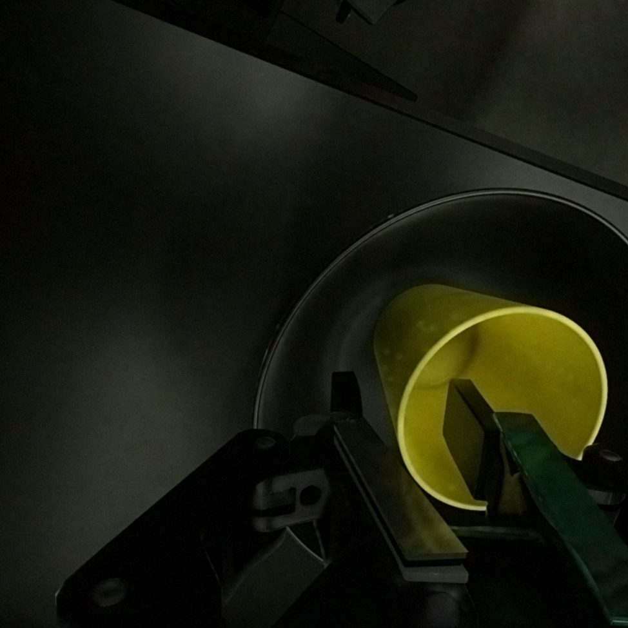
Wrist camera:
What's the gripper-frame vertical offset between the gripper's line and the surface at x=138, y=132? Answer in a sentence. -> I'd say 0.091 m up.
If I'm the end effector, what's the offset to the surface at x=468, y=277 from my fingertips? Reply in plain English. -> 0.048 m to the right, 0.026 m up and 0.085 m forward in the gripper frame.
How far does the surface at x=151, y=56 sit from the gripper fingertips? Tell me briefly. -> About 0.167 m.
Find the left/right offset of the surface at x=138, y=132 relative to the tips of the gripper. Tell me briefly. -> About 0.099 m to the left, I think.
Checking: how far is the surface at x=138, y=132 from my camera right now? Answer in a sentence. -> The camera is 0.211 m from the surface at x=138, y=132.
